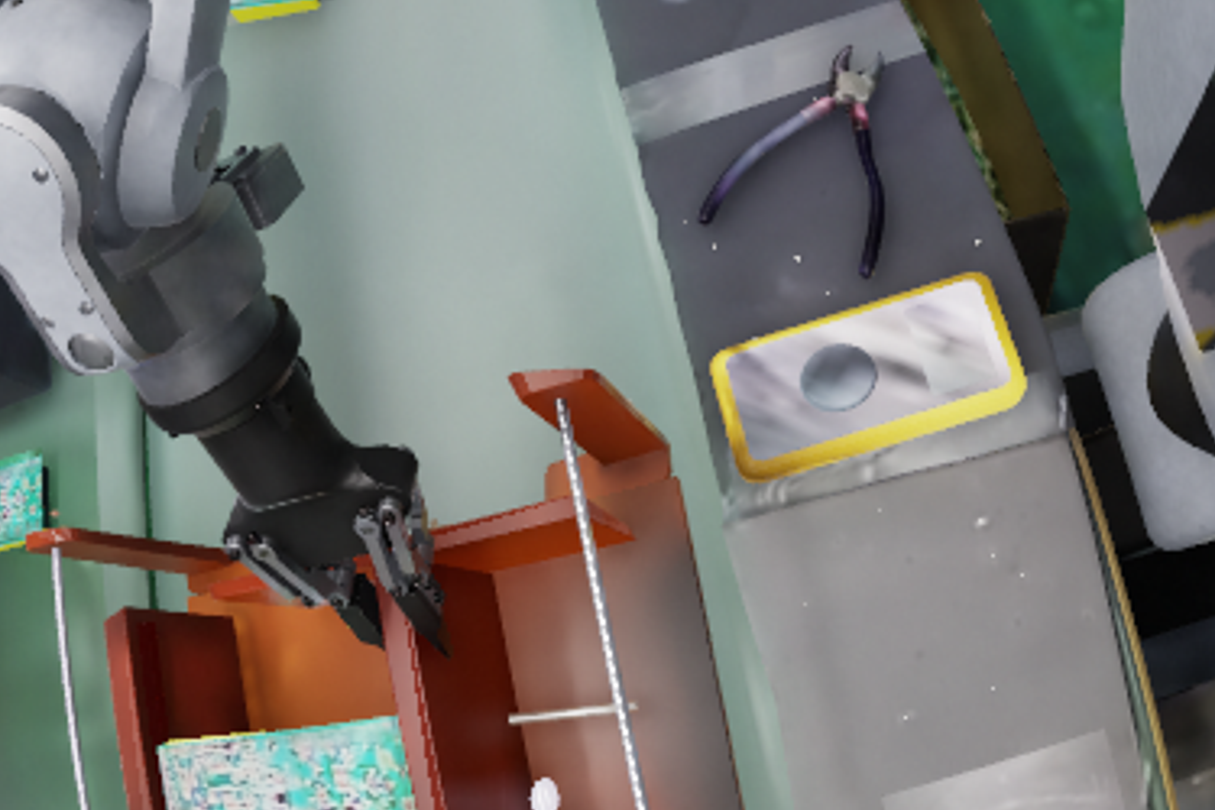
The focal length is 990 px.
(1) Determine the physical width of the yellow-edged rectangular block at pixel column 889, row 348.
A) 8.1cm
B) 32.3cm
C) 16.1cm
D) 64.5cm
Solution: A)
(2) What's the spatial distance between the yellow-edged rectangular block at pixel column 889, row 348 and the green circuit board at pixel column 358, row 808?
A) 19.8cm
B) 37.7cm
C) 71.6cm
Solution: B)
(3) What's the distance from my viewpoint to the green circuit board at pixel column 358, row 808?
A) 27.7cm
B) 17.4cm
C) 43.9cm
D) 11.0cm
Solution: C)
(4) Longest side of the yellow-edged rectangular block at pixel column 889, row 348 — how long?
A) 2.9cm
B) 9.5cm
C) 17.2cm
D) 5.2cm
Solution: C)
(5) Say the depth of the yellow-edged rectangular block at pixel column 889, row 348.
A) 97.8cm
B) 173.9cm
C) 55.0cm
Solution: C)
